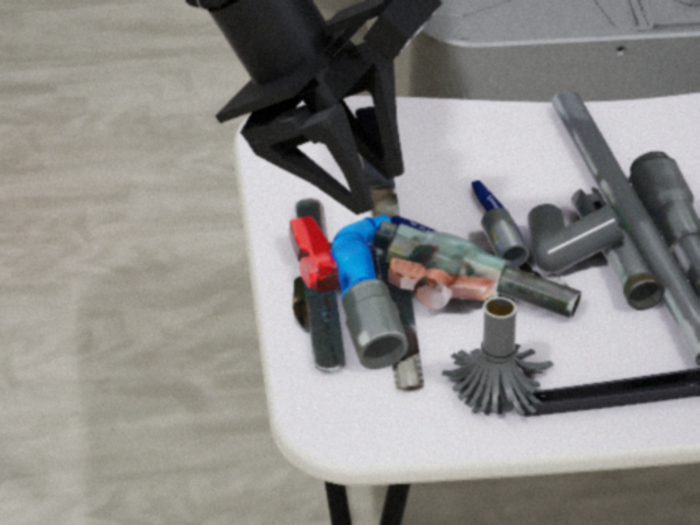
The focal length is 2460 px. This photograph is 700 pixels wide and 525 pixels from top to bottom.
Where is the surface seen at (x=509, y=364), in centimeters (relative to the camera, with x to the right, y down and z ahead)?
(10.4, 6.7, 161.2)

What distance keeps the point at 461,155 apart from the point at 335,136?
1.269ft

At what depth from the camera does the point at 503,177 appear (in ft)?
5.95

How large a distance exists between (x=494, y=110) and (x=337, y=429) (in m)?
0.37

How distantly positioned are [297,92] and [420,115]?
43.7 centimetres

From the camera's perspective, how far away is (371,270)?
1.70 m

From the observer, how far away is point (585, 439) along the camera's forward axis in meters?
1.61

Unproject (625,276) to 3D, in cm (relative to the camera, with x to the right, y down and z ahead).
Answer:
(19.1, 1.0, 170.1)

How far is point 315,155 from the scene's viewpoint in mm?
1829

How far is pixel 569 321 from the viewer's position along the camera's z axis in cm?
169.5

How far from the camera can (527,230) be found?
1769 millimetres

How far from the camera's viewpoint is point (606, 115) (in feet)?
6.15

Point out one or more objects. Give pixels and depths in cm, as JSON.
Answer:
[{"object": "black slotted bar", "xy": [592, 391], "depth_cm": 163.4}, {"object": "grey elbow fitting", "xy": [577, 237], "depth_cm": 171.0}, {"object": "grey bristle pipe brush", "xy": [496, 356], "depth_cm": 160.7}]

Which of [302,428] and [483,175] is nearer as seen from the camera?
[302,428]

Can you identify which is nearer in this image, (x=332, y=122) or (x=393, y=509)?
(x=332, y=122)

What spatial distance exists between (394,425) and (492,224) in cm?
19.3

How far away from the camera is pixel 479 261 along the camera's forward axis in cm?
169.1

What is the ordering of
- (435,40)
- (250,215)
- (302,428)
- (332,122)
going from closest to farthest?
(332,122), (302,428), (250,215), (435,40)
